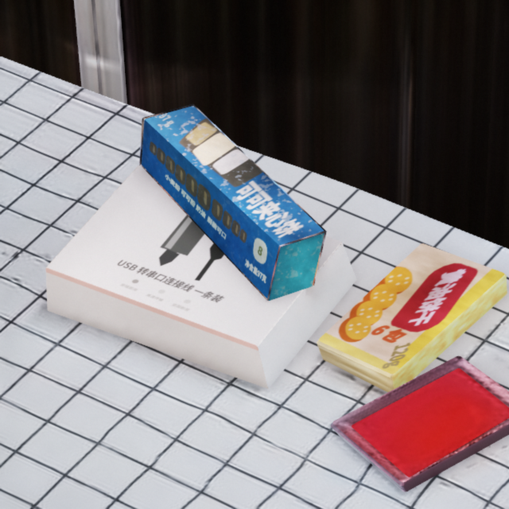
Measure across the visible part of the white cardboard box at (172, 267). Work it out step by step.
True size ~ 21.7 cm
Edges: (78, 232), (321, 323)
Apparent size = sqrt((321 - 78)**2 + (323 - 232)**2) = 259 px
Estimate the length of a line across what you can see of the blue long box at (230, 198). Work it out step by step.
True size ~ 7.3 cm
Edges: (200, 229), (261, 168)
Apparent size = sqrt((261 - 200)**2 + (229 - 168)**2) = 86 px
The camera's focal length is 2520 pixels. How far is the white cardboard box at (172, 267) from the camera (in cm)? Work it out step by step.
Depth = focal length * true size / apparent size = 2520 * 21.7 / 259 = 211.1 cm
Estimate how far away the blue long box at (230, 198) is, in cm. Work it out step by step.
Depth = focal length * true size / apparent size = 2520 * 7.3 / 86 = 213.9 cm
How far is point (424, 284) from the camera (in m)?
2.09
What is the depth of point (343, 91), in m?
2.52
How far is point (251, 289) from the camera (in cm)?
203.9
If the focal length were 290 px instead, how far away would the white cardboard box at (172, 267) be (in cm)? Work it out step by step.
Depth = focal length * true size / apparent size = 290 * 21.7 / 259 = 24.3 cm
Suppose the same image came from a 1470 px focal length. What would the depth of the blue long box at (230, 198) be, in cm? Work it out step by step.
Depth = focal length * true size / apparent size = 1470 * 7.3 / 86 = 124.8 cm
